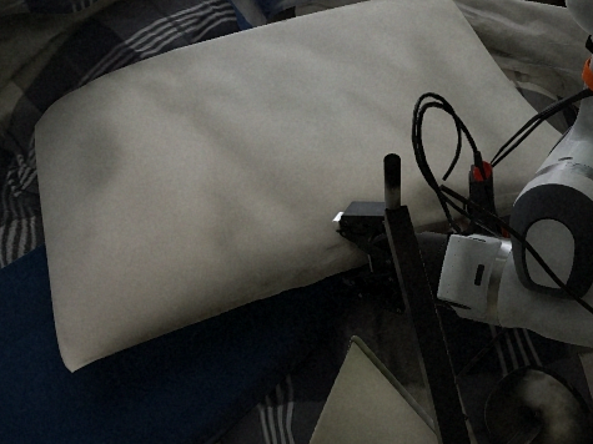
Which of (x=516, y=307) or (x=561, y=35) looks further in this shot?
(x=561, y=35)

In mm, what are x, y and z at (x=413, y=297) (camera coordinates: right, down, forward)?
(90, 58, 655)

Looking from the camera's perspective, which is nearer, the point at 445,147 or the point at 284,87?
the point at 445,147

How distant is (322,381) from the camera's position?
1.02 m

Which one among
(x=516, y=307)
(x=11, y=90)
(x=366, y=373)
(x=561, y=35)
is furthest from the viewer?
(x=561, y=35)

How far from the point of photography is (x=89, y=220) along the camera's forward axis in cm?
98.6

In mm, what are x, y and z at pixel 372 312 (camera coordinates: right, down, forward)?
(95, 113, 1071)

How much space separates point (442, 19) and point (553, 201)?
0.52 m

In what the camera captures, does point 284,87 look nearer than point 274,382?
No

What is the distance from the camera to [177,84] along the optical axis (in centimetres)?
110.5

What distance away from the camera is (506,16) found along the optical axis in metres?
1.33

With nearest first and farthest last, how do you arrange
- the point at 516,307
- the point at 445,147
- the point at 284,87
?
1. the point at 516,307
2. the point at 445,147
3. the point at 284,87

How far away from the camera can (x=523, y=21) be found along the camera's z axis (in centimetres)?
132.2

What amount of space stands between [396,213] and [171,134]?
0.42 metres

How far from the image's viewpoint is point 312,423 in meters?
0.99

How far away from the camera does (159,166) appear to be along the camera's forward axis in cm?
100.5

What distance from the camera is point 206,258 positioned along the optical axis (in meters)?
0.92

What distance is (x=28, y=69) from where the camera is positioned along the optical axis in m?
1.17

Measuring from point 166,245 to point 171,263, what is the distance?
2.4cm

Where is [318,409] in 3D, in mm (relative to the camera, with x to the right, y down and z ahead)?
(26, 218, 998)

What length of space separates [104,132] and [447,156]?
16.70 inches

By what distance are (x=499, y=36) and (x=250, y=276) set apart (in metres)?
0.63

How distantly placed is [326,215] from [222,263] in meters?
0.12
